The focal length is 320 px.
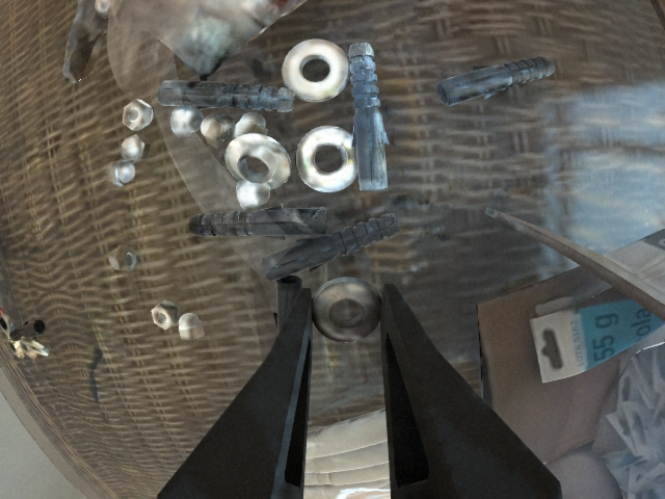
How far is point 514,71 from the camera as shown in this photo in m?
0.092

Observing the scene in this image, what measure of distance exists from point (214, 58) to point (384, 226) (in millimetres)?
89

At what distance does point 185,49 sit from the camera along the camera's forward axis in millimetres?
97

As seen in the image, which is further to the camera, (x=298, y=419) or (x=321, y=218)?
(x=321, y=218)

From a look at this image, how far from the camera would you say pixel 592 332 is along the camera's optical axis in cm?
10.4

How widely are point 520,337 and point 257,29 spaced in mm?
174

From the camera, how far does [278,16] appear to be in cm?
9.2

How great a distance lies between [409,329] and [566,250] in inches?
1.85

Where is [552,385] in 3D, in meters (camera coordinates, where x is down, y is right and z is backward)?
(0.078, 0.127, -0.142)

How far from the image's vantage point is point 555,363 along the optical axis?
11.8cm

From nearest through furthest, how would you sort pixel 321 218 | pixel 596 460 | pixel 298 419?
pixel 298 419, pixel 321 218, pixel 596 460

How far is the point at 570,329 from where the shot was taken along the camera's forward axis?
108 millimetres

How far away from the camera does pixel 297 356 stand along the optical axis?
0.071m

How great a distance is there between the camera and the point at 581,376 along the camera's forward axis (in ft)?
0.461

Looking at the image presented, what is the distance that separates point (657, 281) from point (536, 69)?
101 millimetres

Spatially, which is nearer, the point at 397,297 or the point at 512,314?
the point at 397,297

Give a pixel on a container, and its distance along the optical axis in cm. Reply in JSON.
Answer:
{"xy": [561, 338], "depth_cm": 11.1}

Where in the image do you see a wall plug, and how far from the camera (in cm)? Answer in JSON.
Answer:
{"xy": [365, 116], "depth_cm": 10.0}

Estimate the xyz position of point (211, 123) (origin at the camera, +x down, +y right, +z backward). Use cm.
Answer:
(-4.4, -4.2, -10.0)
